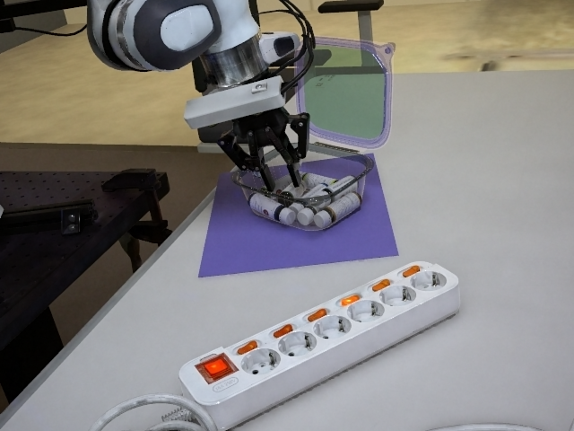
**How much distance separates the camera from the spot at pixel 106,63 (millimetres)? Reply in plain English.**
944 millimeters or so.

**Where along the depth axis is the spot at pixel 318,279, counting from the camera (millimetres)? Reply in plain English.**
879 millimeters or so.

**Estimate the real-world distance between the white power strip at pixel 286,351 and the power cord at pixel 189,403. In millimetres, please. Reply in plain English.**
I'd say 165 millimeters.

**How far does the camera sit from the spot at pixel 170,37 (millimetres)? Reply in plain English.**
It's roughly 832 millimeters from the lens.

